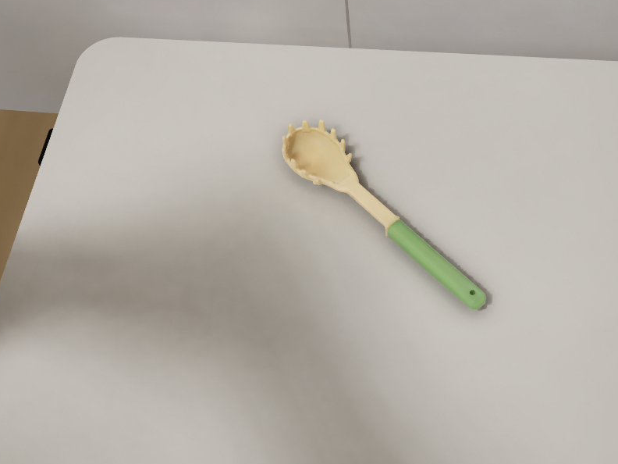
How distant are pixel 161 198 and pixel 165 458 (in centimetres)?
17.9

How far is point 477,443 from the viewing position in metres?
0.59

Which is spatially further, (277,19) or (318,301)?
(277,19)

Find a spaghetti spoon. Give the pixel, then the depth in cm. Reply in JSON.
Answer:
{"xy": [315, 164], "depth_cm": 70.1}

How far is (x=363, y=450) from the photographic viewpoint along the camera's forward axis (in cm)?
59.9

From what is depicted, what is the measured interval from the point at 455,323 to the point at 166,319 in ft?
0.58

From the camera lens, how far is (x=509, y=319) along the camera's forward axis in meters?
0.63

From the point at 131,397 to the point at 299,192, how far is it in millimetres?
172

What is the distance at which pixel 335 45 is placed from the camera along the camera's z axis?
76.6 centimetres

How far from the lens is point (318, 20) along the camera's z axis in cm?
74.7

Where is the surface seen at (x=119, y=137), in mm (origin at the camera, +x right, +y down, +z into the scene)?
(-131, -65, 731)

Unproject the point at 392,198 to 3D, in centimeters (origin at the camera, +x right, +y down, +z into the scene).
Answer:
(5.4, -2.1, 68.4)

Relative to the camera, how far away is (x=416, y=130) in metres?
0.71

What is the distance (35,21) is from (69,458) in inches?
13.81

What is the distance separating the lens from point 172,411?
24.50 inches

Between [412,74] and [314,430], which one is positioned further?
[412,74]

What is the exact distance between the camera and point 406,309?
25.29 inches

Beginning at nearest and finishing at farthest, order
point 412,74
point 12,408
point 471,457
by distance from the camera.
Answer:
point 471,457
point 12,408
point 412,74
